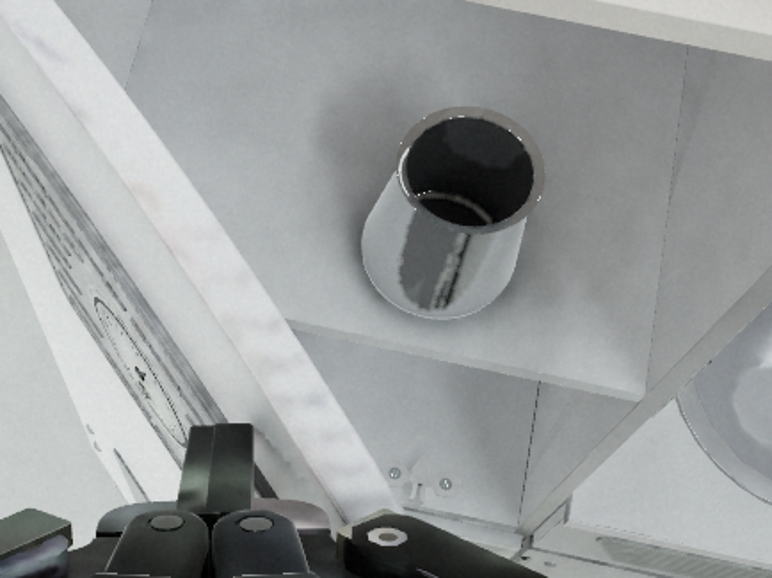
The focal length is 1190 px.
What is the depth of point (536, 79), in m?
0.522
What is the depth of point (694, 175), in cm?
47.2
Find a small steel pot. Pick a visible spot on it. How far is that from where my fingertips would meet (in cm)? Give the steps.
Where the fingertips would meet: at (219, 478), depth ≈ 21.4 cm
Small steel pot: at (431, 205), depth ≈ 49.8 cm
Ahead = object depth − fingertip depth = 49.8 − 21.4 = 28.4 cm
Right of the fingertips ≈ 7.9 cm
Down from the fingertips ≈ -9.2 cm
Distance = √(ahead² + right² + down²) = √(28.4² + 7.9² + (-9.2)²) = 30.9 cm
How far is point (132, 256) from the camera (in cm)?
22.3
